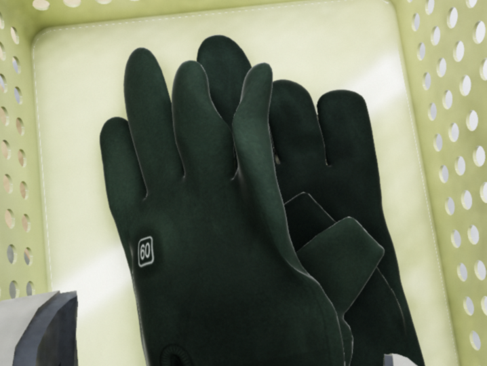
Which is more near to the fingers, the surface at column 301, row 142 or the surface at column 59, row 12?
The surface at column 301, row 142

